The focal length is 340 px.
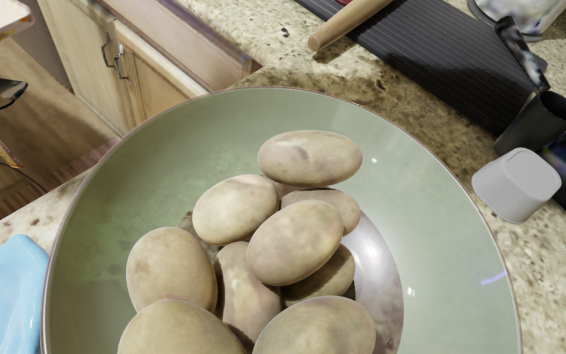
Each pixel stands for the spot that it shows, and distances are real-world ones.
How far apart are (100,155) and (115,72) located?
1.769 feet

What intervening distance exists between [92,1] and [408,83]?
78.0 cm

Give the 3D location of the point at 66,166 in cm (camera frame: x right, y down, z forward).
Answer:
(-83.1, -4.2, 131.6)

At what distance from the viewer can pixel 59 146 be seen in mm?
1357

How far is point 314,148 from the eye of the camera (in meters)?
0.276

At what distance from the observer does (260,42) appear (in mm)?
492

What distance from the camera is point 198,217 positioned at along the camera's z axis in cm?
26.1

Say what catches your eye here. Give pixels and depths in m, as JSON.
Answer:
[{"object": "potato", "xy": [336, 159], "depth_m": 0.277}, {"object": "wooden rolling pin", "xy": [315, 41], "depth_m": 0.459}, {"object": "small white tub", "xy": [517, 176], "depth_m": 0.378}]

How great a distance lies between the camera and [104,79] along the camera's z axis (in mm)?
1061

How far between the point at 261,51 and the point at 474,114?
0.323 metres

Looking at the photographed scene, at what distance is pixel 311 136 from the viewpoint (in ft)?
0.927

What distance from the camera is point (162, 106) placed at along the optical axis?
897mm

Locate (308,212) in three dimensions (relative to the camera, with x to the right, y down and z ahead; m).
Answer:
(0.018, 0.025, 0.240)

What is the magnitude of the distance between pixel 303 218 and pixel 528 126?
0.344m

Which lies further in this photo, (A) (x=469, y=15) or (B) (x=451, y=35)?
(A) (x=469, y=15)

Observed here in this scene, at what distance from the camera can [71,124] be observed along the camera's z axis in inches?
55.95

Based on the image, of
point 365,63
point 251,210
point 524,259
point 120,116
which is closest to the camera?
point 251,210

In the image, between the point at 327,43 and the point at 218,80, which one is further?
the point at 218,80
